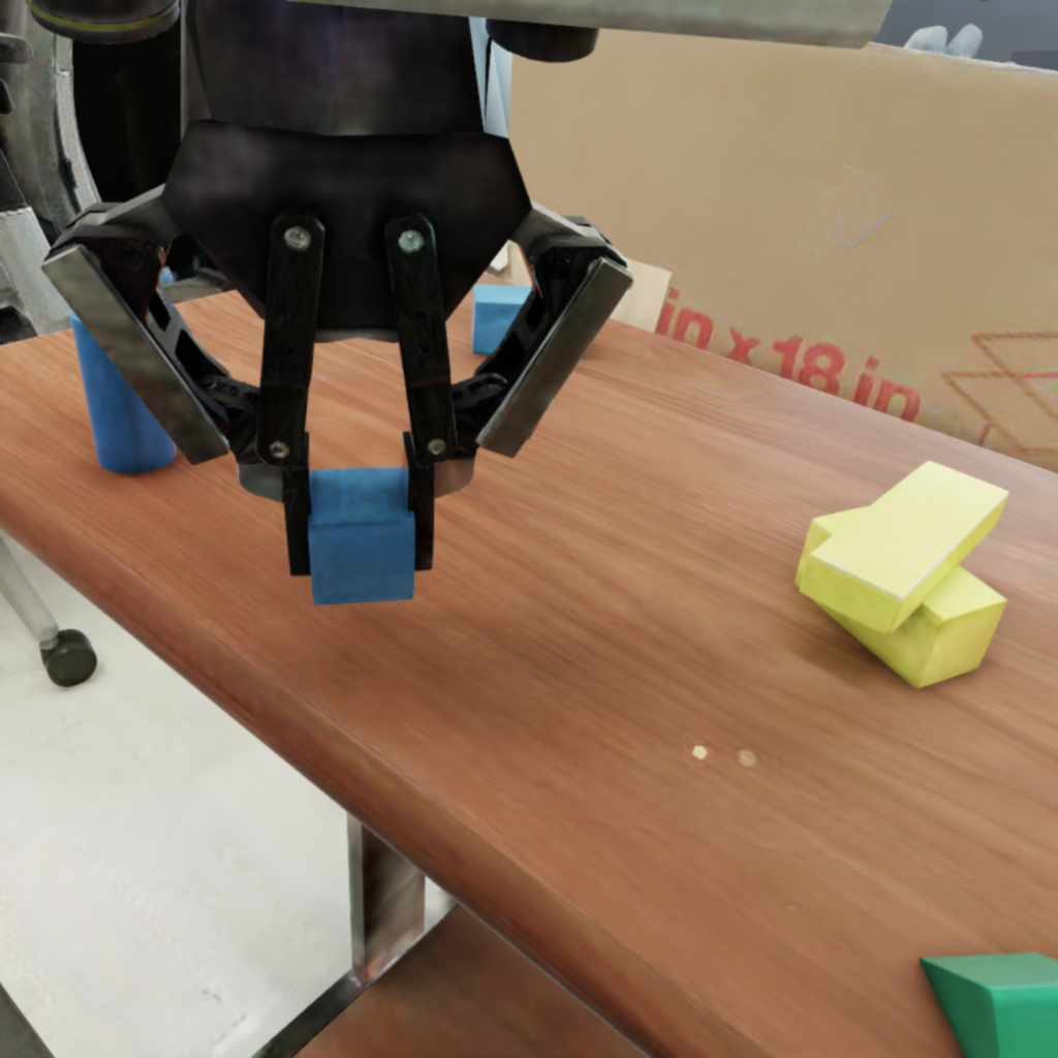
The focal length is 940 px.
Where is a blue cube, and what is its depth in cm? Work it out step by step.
Location: (380, 524)
Edge pixels: (358, 468), (364, 602)
Size in pixels = √((364 − 358)² + (602 − 468)²) = 134 px
Real size ≈ 4.0 cm
Depth = focal length × real size ÷ size in pixels = 940 × 4.0 ÷ 134 = 28.1 cm
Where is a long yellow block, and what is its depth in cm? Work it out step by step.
Location: (911, 518)
Edge pixels: (868, 507), (943, 579)
Size in pixels = √((943 − 868)² + (579 − 507)²) = 104 px
Real size ≈ 3.2 cm
Depth = focal length × real size ÷ size in pixels = 940 × 3.2 ÷ 104 = 28.9 cm
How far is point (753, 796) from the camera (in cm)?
25.5
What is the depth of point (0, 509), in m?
0.355
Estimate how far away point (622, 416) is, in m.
0.448
